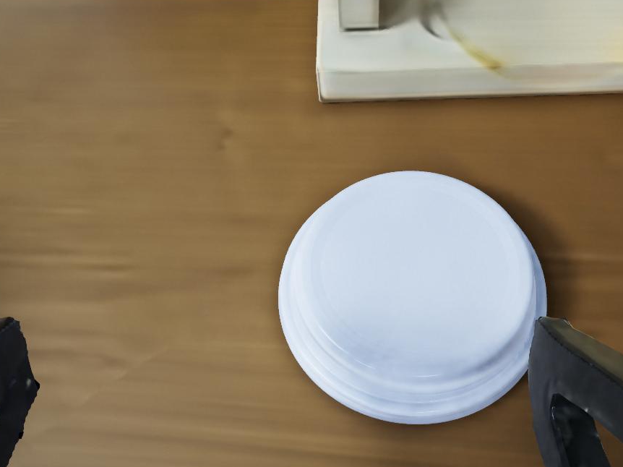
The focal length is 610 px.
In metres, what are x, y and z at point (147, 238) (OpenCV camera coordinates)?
(-0.056, 0.002, 0.208)

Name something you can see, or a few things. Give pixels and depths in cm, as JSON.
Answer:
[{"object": "white lid", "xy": [411, 314], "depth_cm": 16.6}]

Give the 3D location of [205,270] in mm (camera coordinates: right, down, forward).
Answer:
(-34, 12, 200)

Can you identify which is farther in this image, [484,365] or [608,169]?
[608,169]

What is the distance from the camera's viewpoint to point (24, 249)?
21.0 cm

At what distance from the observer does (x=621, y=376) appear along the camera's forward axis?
3.14 inches

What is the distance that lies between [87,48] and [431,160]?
0.15 m

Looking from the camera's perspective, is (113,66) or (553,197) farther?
(113,66)

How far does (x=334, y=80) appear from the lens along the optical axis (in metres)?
0.22

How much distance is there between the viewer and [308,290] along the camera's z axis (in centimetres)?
17.2

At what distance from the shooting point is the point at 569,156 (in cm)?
21.1

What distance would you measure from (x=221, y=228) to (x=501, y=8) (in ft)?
0.43

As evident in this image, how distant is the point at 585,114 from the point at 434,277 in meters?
0.10

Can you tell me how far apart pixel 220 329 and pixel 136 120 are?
95 mm

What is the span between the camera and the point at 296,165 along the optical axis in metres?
0.22

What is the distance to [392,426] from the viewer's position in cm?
16.9

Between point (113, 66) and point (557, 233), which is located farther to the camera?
point (113, 66)

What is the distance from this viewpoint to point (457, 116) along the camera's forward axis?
224 millimetres
